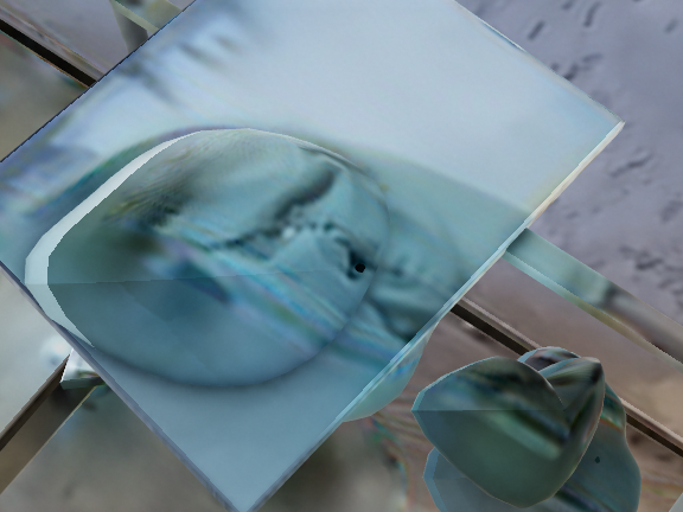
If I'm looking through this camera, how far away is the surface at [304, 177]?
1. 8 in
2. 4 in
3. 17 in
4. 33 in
4.

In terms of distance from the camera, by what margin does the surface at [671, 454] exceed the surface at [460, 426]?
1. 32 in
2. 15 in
2.

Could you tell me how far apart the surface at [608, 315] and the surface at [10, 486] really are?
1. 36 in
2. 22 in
2.

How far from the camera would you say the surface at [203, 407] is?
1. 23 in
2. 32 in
2.

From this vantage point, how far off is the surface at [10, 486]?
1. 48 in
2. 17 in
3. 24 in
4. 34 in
1.

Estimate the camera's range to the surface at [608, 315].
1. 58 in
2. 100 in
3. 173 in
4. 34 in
4.

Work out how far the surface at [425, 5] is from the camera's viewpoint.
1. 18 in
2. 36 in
2.

